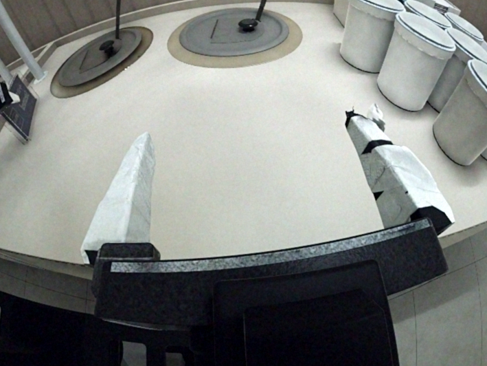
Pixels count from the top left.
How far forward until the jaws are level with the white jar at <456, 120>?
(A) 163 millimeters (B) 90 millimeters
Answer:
B
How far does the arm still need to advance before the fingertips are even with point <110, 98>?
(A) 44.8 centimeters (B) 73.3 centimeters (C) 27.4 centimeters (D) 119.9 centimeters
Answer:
C
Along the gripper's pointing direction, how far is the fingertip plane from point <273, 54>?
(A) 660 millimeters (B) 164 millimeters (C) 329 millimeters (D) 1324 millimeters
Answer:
C
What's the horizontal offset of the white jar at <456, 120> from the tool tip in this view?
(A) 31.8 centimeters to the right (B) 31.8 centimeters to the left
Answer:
A
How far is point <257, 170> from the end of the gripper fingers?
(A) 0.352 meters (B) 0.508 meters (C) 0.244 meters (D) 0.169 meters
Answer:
D
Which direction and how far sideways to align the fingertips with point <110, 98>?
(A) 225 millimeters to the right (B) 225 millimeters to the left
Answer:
B
